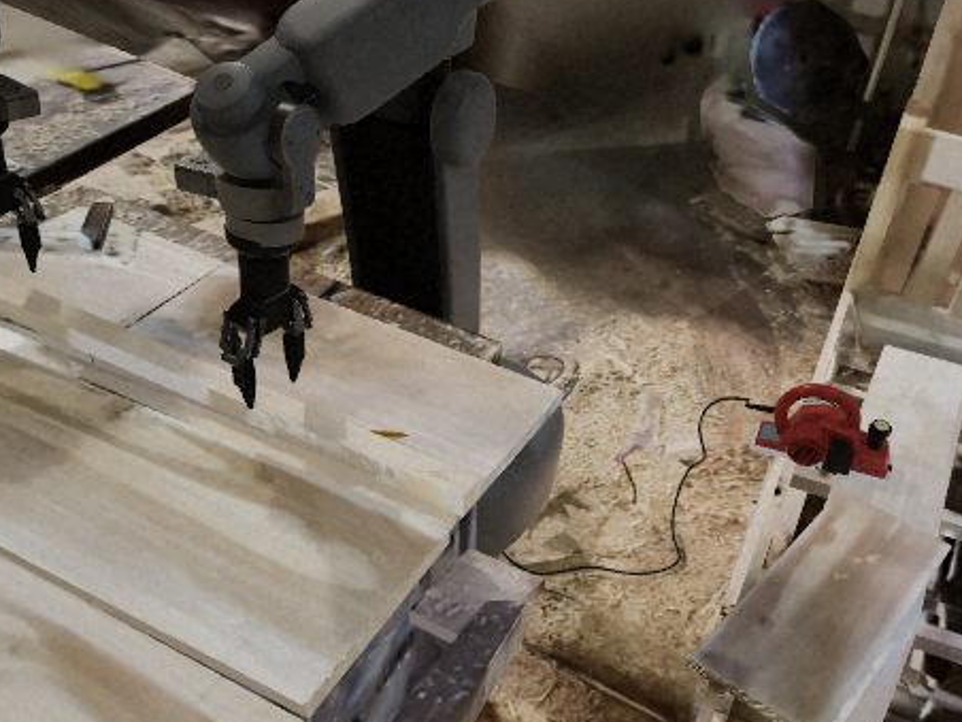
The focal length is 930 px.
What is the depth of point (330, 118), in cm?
88.9
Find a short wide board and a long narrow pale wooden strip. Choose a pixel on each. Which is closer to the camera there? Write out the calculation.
Short wide board: at (835, 614), depth: about 150.4 cm
Long narrow pale wooden strip: at (45, 320), depth: about 110.5 cm
Comparison: 110.5 < 150.4
Closer to the camera: long narrow pale wooden strip
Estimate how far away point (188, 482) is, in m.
0.95
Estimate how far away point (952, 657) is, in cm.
160.5
